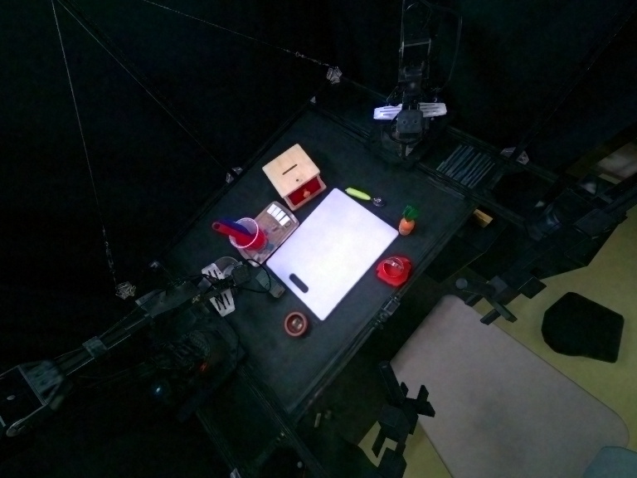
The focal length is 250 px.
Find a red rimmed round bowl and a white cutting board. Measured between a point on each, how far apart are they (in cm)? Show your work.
Red rimmed round bowl: pixel (299, 327), depth ≈ 74.7 cm
White cutting board: pixel (349, 250), depth ≈ 79.4 cm
Offset across the image ≈ 27.9 cm
Depth offset = 79.4 − 74.7 = 4.7 cm
Straight-line distance = √(offset across the image² + depth offset²) = √(27.9² + 4.7²) = 28.3 cm
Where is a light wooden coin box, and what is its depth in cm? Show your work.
Location: (299, 181)
Edge pixels: (280, 154), (311, 198)
Span in the image = √((311 − 280)² + (198 − 154)²) = 54 px
Physical span ≈ 18.3 cm
Depth = focal length × physical span / span in the image = 250 × 18.3 / 54 = 84.7 cm
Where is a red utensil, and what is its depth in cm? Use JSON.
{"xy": [224, 229], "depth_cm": 75.2}
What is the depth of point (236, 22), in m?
0.69
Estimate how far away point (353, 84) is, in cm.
100.5
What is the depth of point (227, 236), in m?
0.93
